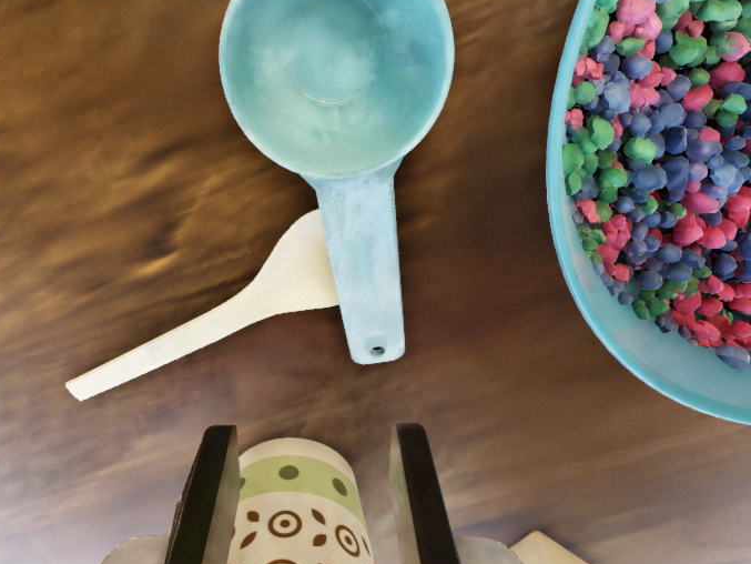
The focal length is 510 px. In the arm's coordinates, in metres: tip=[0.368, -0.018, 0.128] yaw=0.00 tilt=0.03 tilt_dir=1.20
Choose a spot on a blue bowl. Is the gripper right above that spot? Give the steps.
Blue bowl: at (699, 374)
Going straight down, the gripper lands at: (315, 296)
Gap right in the image ≈ 0.108 m
Gap up in the image ≈ 0.004 m
Image right, in the arm's axes = (cos(yaw), sin(yaw)) = (cos(0.00), sin(0.00)) = (1.000, 0.000)
Image up, in the arm's axes = (-sin(yaw), cos(yaw)) = (0.000, 1.000)
Move = gap right · image right + gap up · image up = 0.108 · (1.000, 0.000) + 0.004 · (0.000, 1.000) = (0.108, 0.004) m
Goal = tip + move = (0.368, -0.018) + (0.108, 0.004) = (0.476, -0.014) m
Distance to move = √(0.108² + 0.004²) = 0.108 m
Lined up (within 0.02 m)? 0.108 ≥ 0.02, so no
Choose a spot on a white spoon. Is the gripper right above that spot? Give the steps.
White spoon: at (307, 257)
Going straight down, the gripper lands at: (315, 296)
Gap right in the image ≈ -0.003 m
Gap up in the image ≈ 0.018 m
Image right, in the arm's axes = (cos(yaw), sin(yaw)) = (cos(0.00), sin(0.00)) = (1.000, 0.000)
Image up, in the arm's axes = (-sin(yaw), cos(yaw)) = (0.000, 1.000)
Move = gap right · image right + gap up · image up = -0.003 · (1.000, 0.000) + 0.018 · (0.000, 1.000) = (-0.003, 0.018) m
Goal = tip + move = (0.368, -0.018) + (-0.003, 0.018) = (0.365, 0.000) m
Distance to move = √((-0.003)² + 0.018²) = 0.018 m
Lined up (within 0.02 m)? 0.018 < 0.02, so yes
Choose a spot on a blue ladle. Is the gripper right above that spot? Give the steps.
Blue ladle: at (326, 40)
Going straight down, the gripper lands at: (315, 296)
Gap right in the image ≈ 0.004 m
Gap up in the image ≈ 0.090 m
Image right, in the arm's axes = (cos(yaw), sin(yaw)) = (cos(0.00), sin(0.00)) = (1.000, 0.000)
Image up, in the arm's axes = (-sin(yaw), cos(yaw)) = (0.000, 1.000)
Move = gap right · image right + gap up · image up = 0.004 · (1.000, 0.000) + 0.090 · (0.000, 1.000) = (0.004, 0.090) m
Goal = tip + move = (0.368, -0.018) + (0.004, 0.090) = (0.372, 0.072) m
Distance to move = √(0.004² + 0.090²) = 0.090 m
Lined up (within 0.02 m)? 0.090 ≥ 0.02, so no
